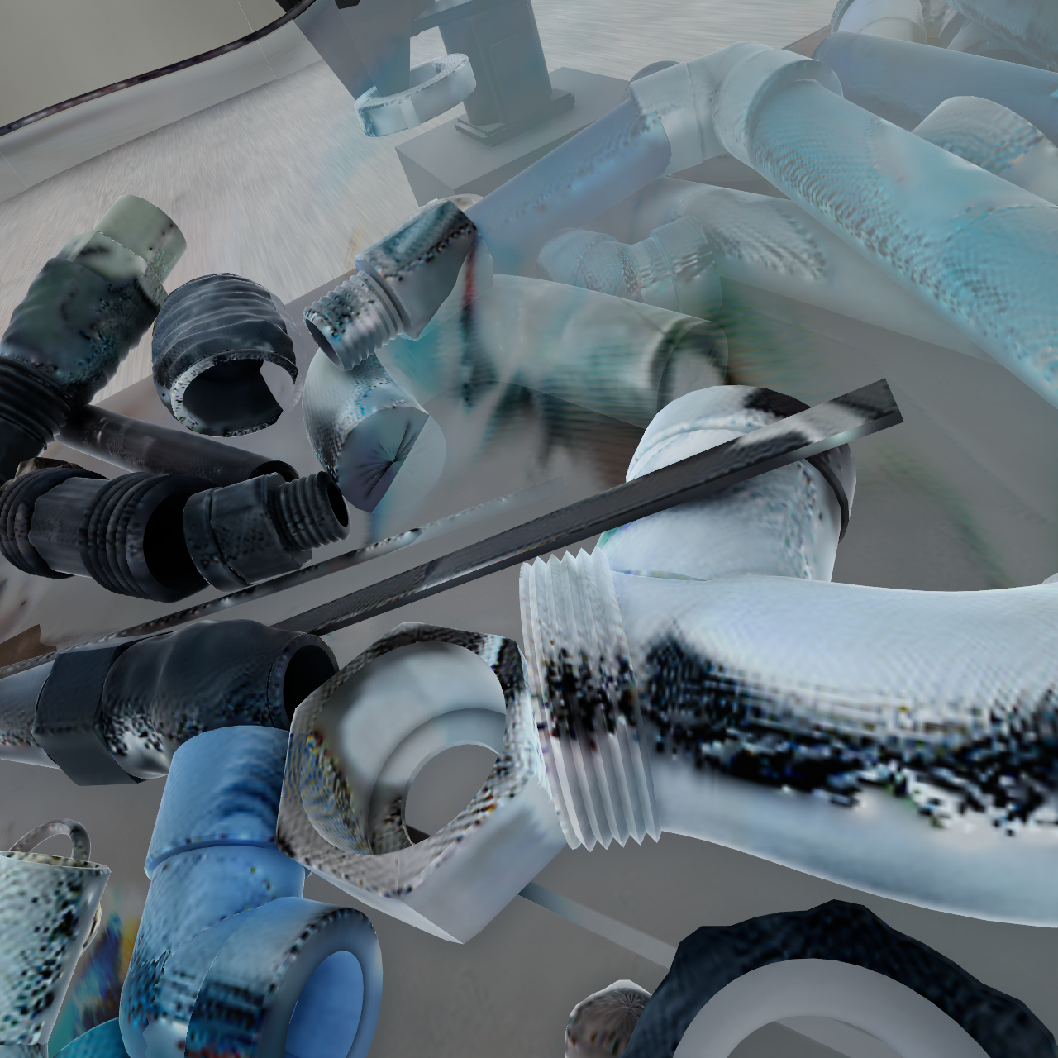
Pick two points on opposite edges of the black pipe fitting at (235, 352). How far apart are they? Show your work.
True span ≈ 4.9 cm
Edges: (152, 370), (292, 341)
Span in pixels = sqrt((292 - 152)^2 + (370 - 341)^2) = 143 px
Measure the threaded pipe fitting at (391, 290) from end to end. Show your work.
True span ≈ 5.6 cm
Edges: (326, 356), (467, 215)
Span in pixels = sqrt((467 - 326)^2 + (356 - 215)^2) = 199 px
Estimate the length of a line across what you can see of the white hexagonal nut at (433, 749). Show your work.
True span ≈ 4.8 cm
Edges: (405, 922), (454, 628)
Span in pixels = sqrt((454 - 405)^2 + (922 - 628)^2) = 298 px
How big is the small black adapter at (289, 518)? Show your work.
True span ≈ 4.3 cm
Edges: (187, 550), (346, 501)
Span in pixels = sqrt((346 - 187)^2 + (550 - 501)^2) = 166 px
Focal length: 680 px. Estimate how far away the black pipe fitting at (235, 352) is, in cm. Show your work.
Depth = focal length * true span / span in pixels = 680 * 4.9 / 143 = 23.3 cm
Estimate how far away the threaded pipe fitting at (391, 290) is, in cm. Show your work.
Depth = focal length * true span / span in pixels = 680 * 5.6 / 199 = 19.1 cm
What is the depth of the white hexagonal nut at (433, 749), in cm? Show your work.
Depth = focal length * true span / span in pixels = 680 * 4.8 / 298 = 11.0 cm
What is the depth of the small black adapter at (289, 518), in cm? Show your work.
Depth = focal length * true span / span in pixels = 680 * 4.3 / 166 = 17.6 cm
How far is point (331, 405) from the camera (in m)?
0.19
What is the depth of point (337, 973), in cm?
11.0
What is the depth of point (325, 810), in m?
0.12
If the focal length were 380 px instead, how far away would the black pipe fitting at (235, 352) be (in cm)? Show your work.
Depth = focal length * true span / span in pixels = 380 * 4.9 / 143 = 13.0 cm
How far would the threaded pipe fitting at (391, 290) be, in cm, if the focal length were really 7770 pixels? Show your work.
Depth = focal length * true span / span in pixels = 7770 * 5.6 / 199 = 218.7 cm
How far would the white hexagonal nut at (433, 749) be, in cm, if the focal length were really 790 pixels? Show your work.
Depth = focal length * true span / span in pixels = 790 * 4.8 / 298 = 12.7 cm
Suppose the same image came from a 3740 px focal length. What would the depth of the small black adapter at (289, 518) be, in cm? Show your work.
Depth = focal length * true span / span in pixels = 3740 * 4.3 / 166 = 96.9 cm
